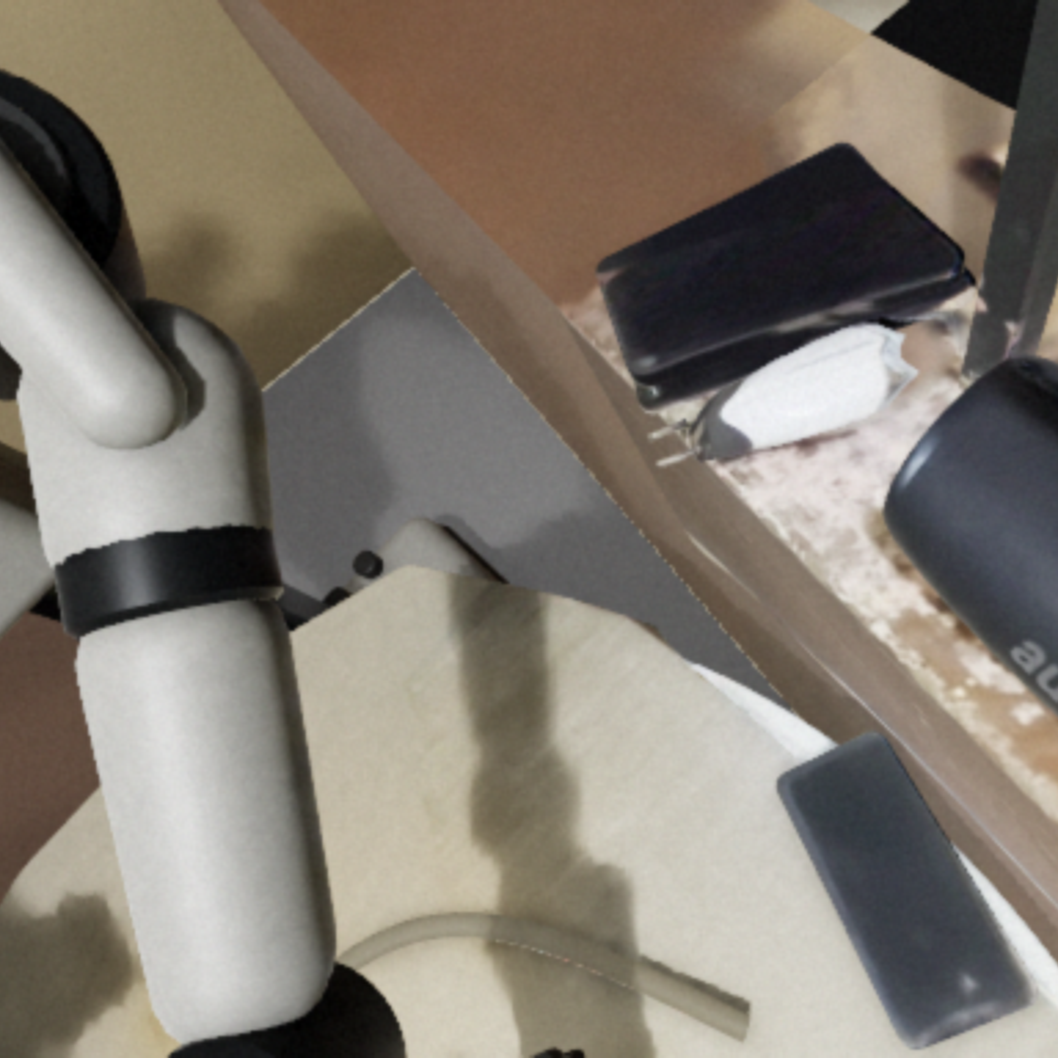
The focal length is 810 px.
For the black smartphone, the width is 70 millimeters.
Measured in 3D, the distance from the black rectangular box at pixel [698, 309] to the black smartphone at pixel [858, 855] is 303 millimeters.
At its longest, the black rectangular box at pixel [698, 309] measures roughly 160 millimeters.
